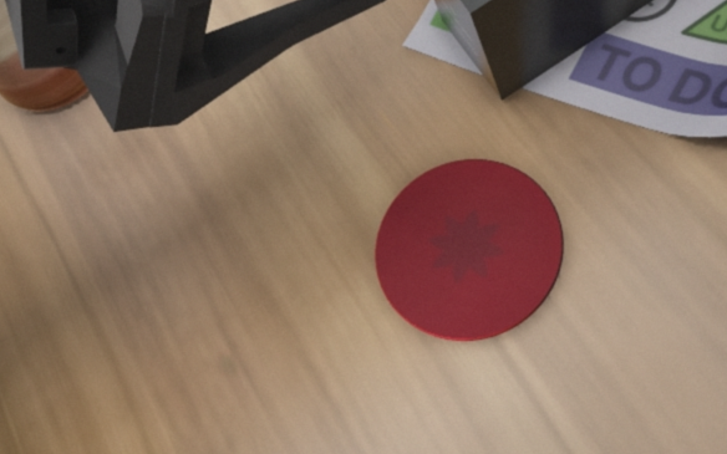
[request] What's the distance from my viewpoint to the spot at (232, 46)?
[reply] Around 218 millimeters.
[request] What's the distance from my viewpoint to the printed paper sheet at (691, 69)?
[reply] Estimated at 365 millimeters.
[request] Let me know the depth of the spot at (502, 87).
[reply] I'd say 381 millimeters.
